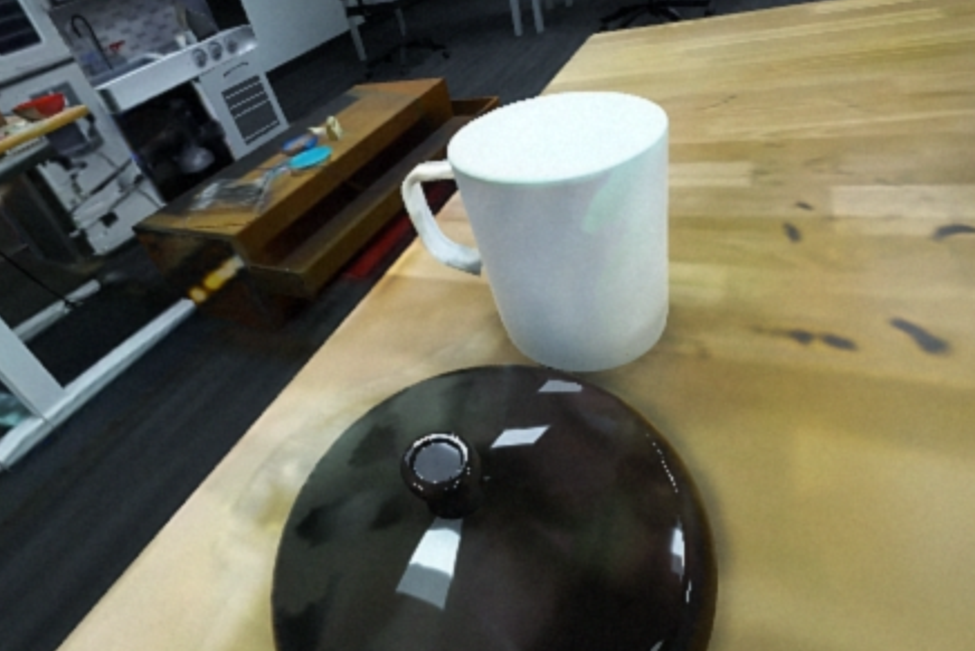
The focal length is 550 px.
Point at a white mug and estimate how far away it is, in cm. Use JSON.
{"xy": [562, 204], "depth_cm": 16.1}
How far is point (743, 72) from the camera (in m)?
0.399
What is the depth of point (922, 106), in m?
0.297
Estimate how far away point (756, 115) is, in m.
0.338
